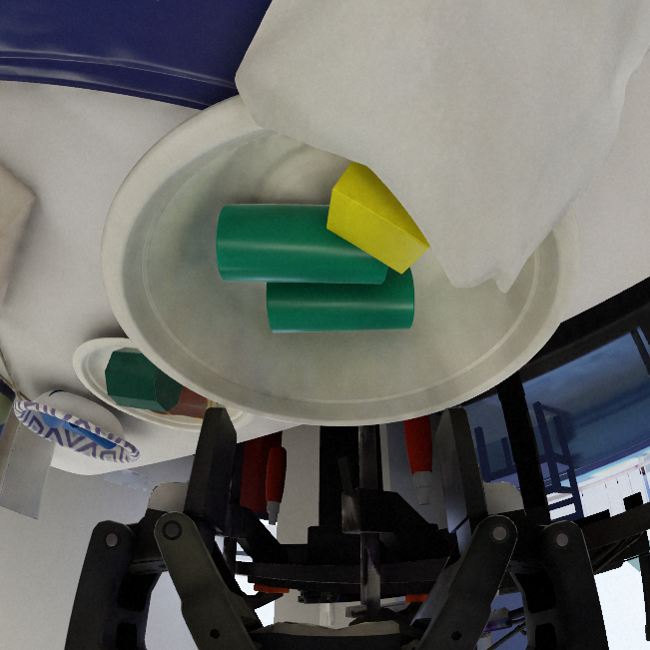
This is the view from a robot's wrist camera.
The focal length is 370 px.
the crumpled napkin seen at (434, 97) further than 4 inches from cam no
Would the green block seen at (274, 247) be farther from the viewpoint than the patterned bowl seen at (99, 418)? no
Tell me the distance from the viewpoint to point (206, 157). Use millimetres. 73 millimetres
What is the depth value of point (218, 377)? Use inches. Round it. 6 inches
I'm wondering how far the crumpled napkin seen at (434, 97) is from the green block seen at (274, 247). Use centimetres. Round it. 8 centimetres
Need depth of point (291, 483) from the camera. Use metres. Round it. 1.76 metres
